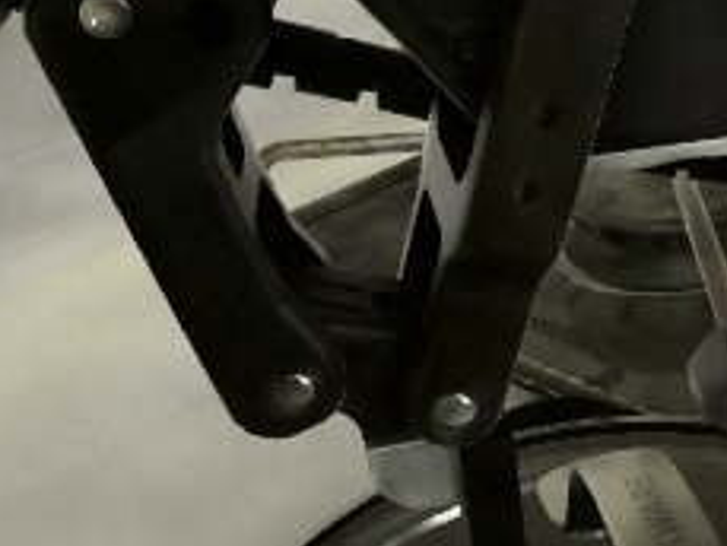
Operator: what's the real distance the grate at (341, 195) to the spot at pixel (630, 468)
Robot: I get 25.6 cm.
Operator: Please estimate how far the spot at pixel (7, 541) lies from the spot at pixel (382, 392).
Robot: Just about 17.7 cm.
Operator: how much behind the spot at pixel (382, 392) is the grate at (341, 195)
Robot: I'd say 28.7 cm.
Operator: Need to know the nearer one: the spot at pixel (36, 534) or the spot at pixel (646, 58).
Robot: The spot at pixel (646, 58) is closest.
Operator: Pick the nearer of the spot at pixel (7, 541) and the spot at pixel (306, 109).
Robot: It looks like the spot at pixel (7, 541) is nearer.
